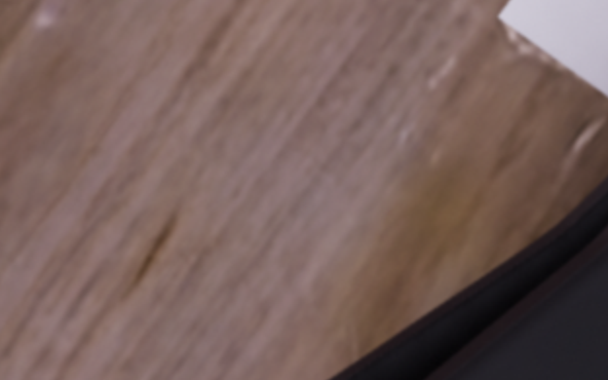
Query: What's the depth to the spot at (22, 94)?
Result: 530 mm
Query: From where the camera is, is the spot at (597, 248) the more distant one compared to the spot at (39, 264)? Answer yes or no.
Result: no
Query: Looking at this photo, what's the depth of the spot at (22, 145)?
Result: 529 mm
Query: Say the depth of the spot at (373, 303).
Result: 507 mm
